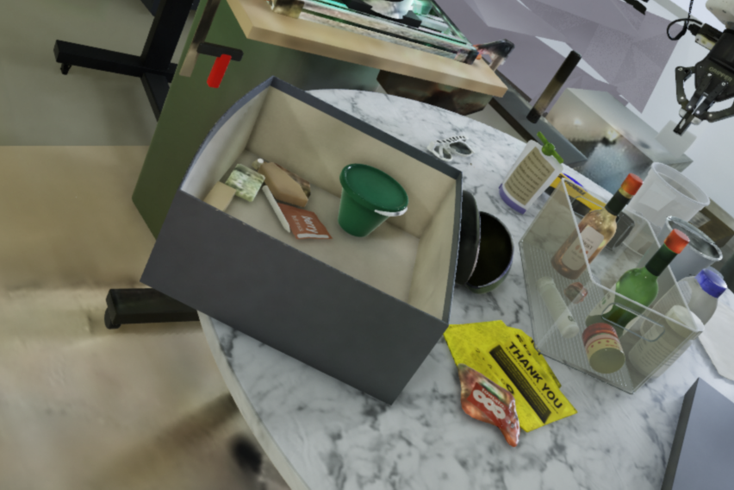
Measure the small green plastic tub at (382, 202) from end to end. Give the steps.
Real size ≈ 8.4 cm
Opposite edges: (340, 199), (408, 202)
Size in the image = sqrt((408 - 340)^2 + (202 - 199)^2) = 68 px
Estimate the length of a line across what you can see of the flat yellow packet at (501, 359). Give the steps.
Real size ≈ 15.2 cm
Opposite edges: (463, 323), (563, 418)
Size in the image = sqrt((563 - 463)^2 + (418 - 323)^2) = 138 px
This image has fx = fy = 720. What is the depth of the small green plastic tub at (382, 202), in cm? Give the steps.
Distance = focal length * real size / size in the image = 720 * 8.4 / 68 = 88.9 cm
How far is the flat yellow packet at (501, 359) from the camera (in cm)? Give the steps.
Distance = focal length * real size / size in the image = 720 * 15.2 / 138 = 79.3 cm
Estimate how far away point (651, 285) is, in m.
0.93
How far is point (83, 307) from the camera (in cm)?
153.5
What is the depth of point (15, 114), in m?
1.93
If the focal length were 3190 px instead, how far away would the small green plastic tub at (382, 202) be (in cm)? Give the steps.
Distance = focal length * real size / size in the image = 3190 * 8.4 / 68 = 394.1 cm
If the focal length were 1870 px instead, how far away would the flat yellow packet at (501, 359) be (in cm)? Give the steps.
Distance = focal length * real size / size in the image = 1870 * 15.2 / 138 = 206.0 cm
